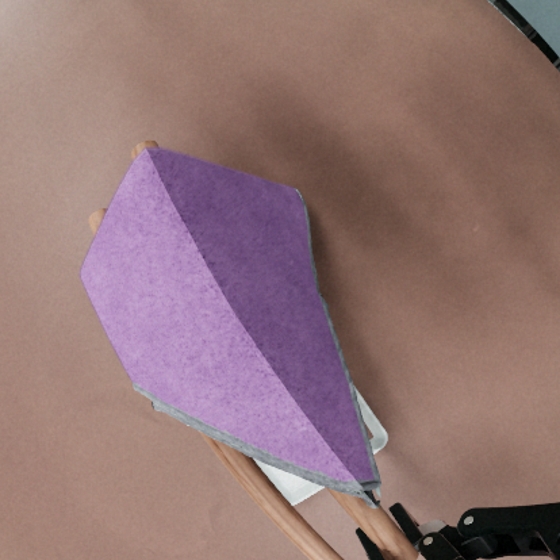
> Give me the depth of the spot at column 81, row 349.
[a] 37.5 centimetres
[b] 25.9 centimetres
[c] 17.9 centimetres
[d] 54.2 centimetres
b
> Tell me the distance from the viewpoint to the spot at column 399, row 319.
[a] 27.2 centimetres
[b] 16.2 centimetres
a
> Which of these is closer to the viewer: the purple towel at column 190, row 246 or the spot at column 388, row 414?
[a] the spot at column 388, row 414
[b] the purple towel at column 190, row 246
b
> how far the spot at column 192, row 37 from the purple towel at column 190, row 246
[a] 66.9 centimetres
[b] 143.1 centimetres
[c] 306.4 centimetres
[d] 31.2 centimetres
d
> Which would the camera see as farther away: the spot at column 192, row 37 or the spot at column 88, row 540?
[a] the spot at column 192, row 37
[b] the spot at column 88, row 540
a
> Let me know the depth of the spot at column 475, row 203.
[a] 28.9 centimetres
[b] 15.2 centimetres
a
